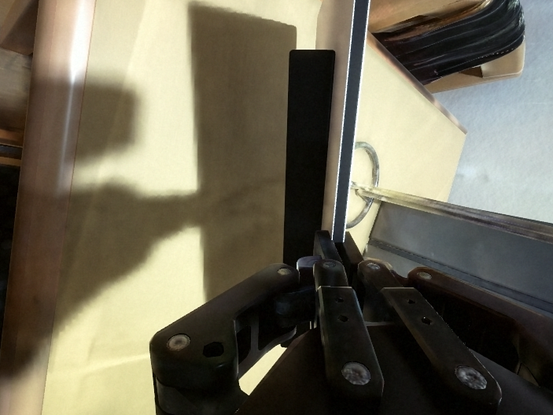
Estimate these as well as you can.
Could you figure out which of the point at x=274, y=183 and the point at x=176, y=249 is farther away?
A) the point at x=176, y=249
B) the point at x=274, y=183
B
Could you figure out which of the point at x=487, y=234 and the point at x=462, y=379 is farther away?
A) the point at x=487, y=234
B) the point at x=462, y=379
A
Could you figure out which of the point at x=457, y=387 and the point at x=23, y=228 is farther away?
A) the point at x=457, y=387
B) the point at x=23, y=228
B
Along the viewing direction, how far away is the point at x=291, y=268?
A) 21.5 cm
B) 11.8 cm
B
Q: distance between the point at x=487, y=234 and the point at x=176, y=249?
A) 42.0 cm
B) 71.5 cm
A
How far is the point at x=274, y=183 from the point at x=291, y=268?
A) 6.5 cm
B) 10.1 cm
C) 24.7 cm
D) 15.8 cm
C
